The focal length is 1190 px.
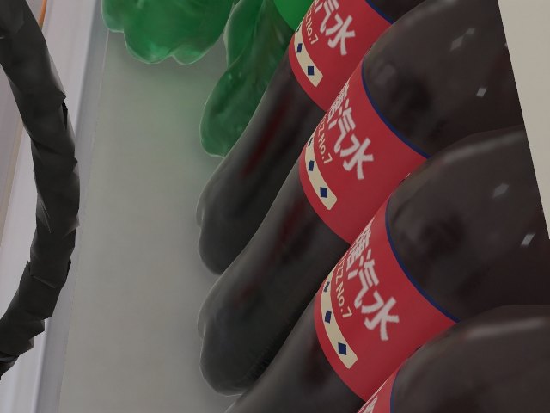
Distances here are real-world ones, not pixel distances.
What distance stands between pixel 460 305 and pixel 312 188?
95mm

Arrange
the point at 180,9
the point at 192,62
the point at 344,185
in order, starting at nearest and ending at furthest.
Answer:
the point at 344,185
the point at 180,9
the point at 192,62

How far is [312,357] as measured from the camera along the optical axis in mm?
375

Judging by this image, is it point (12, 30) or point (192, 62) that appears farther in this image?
point (192, 62)

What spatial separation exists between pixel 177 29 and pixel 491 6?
0.807 feet

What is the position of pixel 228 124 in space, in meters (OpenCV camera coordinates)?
(-0.022, -0.038, 0.548)

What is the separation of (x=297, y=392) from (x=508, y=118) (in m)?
0.110

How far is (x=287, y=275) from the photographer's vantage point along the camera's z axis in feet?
1.412

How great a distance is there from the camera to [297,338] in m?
0.387

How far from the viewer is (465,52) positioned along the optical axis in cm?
36.1

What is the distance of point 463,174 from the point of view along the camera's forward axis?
1.074ft

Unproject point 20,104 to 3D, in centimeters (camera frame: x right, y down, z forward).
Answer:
(-4.9, -1.9, 22.8)

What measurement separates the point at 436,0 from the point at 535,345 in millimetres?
139

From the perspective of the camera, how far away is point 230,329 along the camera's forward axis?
0.460 m

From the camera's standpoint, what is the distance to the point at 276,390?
1.304ft

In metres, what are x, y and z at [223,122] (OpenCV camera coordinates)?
(-0.024, -0.039, 0.551)

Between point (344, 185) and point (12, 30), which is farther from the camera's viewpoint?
point (344, 185)

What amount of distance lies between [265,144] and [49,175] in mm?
239

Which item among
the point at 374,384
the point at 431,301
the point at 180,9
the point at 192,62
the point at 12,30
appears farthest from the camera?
the point at 192,62

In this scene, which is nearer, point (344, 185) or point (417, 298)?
point (417, 298)

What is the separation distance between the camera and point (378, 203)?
0.391 m

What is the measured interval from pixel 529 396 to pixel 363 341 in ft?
0.283

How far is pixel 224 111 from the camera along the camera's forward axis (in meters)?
0.549
